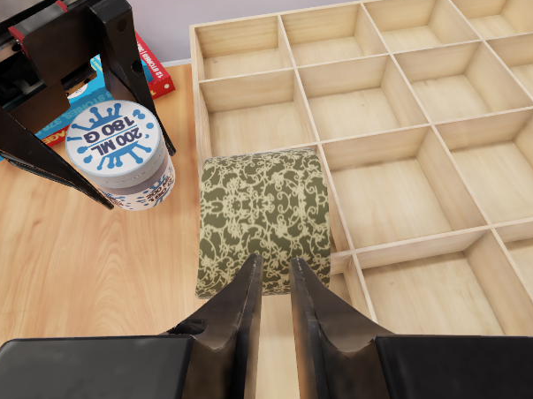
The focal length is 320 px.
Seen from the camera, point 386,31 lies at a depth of 46 cm.
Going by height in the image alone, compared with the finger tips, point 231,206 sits higher.
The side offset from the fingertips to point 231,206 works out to 2 cm to the left.
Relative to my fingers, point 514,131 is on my right.
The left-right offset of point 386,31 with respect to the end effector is 17 cm to the right.
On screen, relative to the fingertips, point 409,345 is lower.
